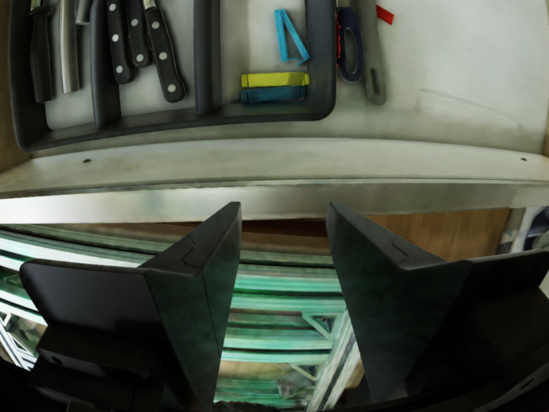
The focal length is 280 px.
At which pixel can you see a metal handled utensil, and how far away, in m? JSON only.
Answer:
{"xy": [73, 86], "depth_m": 0.227}

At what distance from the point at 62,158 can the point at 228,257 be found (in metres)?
0.286

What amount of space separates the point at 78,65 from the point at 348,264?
1.071ft

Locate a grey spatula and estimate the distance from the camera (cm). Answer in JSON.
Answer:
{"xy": [369, 32], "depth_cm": 24.6}

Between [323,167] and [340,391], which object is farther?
[340,391]

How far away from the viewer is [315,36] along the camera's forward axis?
226 millimetres

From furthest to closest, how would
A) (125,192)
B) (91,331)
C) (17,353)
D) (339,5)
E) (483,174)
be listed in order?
(17,353) → (339,5) → (483,174) → (125,192) → (91,331)

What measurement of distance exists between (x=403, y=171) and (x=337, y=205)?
0.094 m

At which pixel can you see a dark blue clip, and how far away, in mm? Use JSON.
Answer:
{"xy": [285, 95], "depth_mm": 256}

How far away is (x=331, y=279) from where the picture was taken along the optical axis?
0.725ft

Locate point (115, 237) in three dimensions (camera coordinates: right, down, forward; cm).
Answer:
(-14.7, 2.9, 23.3)

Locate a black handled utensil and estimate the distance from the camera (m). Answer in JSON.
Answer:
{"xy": [39, 45], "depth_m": 0.196}

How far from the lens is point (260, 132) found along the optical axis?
28.8cm

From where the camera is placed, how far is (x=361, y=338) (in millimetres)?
77

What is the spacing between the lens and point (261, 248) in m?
0.246

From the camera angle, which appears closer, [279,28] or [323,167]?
[323,167]

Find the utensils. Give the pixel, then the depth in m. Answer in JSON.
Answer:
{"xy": [173, 95], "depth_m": 0.243}

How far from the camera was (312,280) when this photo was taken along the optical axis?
0.722 feet

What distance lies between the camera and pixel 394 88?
276 mm

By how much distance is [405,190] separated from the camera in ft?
0.500

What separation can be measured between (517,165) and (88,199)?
369mm

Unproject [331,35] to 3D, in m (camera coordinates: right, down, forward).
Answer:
(0.047, -0.143, 0.205)
